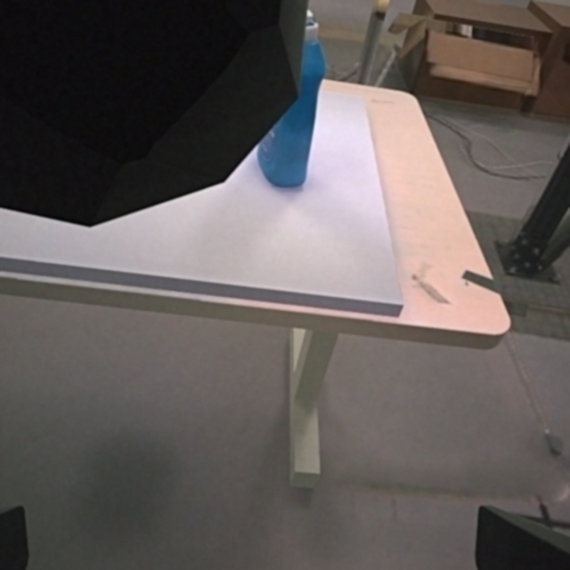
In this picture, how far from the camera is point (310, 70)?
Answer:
569 millimeters
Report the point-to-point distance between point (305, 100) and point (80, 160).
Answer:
607 millimeters
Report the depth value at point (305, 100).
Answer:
591 millimeters
